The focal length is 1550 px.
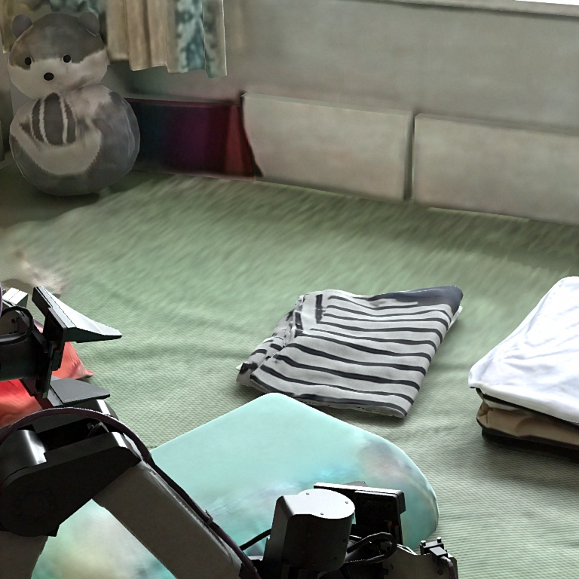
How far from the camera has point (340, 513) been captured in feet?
4.784

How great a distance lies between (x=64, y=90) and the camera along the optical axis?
9.462 ft

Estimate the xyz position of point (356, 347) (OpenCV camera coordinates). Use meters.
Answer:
(0.101, 0.086, 2.315)

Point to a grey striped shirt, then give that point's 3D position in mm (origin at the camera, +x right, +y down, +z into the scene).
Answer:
(395, 344), at (158, 82, 2321)

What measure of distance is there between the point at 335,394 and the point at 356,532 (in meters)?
0.670

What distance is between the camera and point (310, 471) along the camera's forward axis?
1.859 m

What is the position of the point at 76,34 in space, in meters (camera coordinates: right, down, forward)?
(-0.393, -0.471, 2.866)

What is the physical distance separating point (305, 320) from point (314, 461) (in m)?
0.544

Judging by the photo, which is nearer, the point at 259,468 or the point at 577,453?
the point at 259,468

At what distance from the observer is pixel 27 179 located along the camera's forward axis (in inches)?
116.69

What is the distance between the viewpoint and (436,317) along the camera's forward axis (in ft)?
7.787

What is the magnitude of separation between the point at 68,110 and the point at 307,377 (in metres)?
0.867

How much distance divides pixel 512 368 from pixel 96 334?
1.880 feet

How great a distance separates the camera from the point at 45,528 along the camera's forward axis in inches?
52.43

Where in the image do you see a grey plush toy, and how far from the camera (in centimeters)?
(62, 124), 286.1 centimeters

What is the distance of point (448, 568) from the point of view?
4.889ft

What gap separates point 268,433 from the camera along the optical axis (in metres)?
1.942

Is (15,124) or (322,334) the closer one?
(322,334)

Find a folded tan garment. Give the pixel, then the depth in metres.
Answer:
(545, 434), 2.046 metres

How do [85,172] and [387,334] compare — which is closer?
[387,334]
